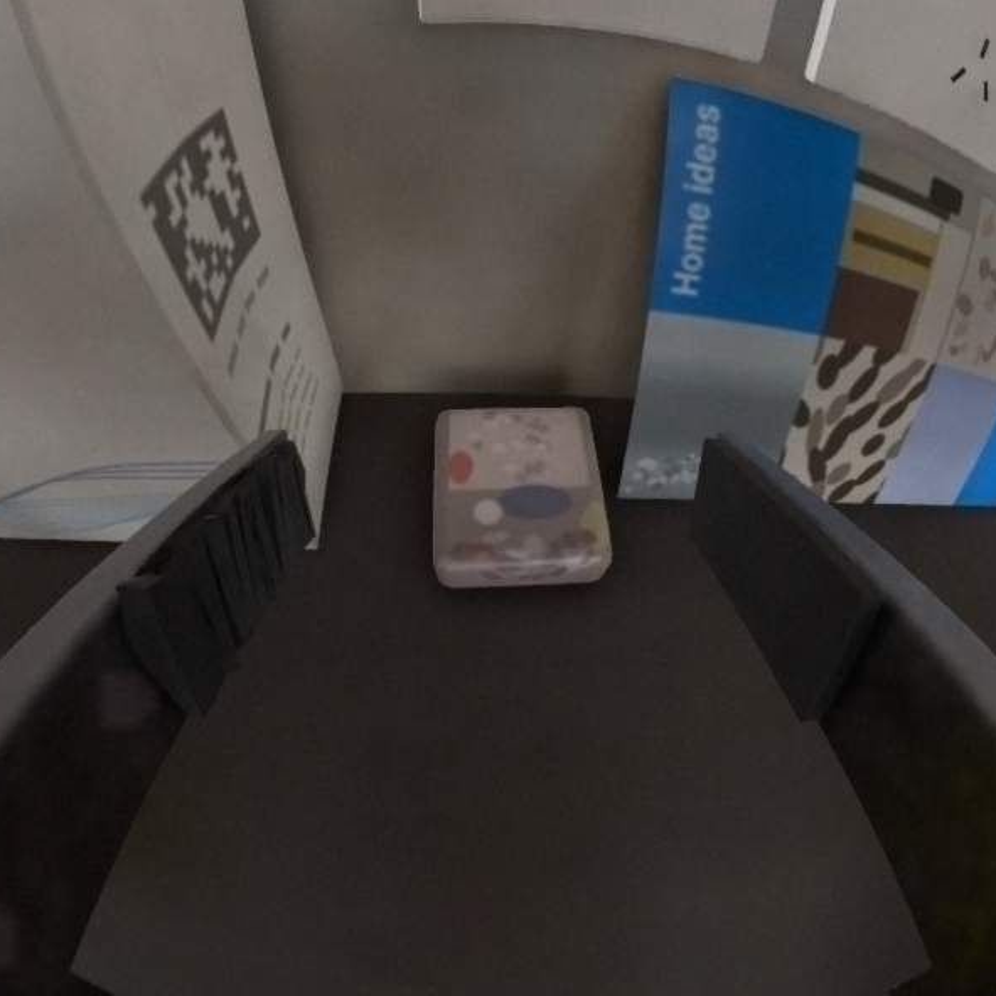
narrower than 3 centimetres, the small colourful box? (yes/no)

no

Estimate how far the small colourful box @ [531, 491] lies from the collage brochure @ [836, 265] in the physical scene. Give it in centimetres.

12.2 centimetres

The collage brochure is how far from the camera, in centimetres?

11.7 centimetres

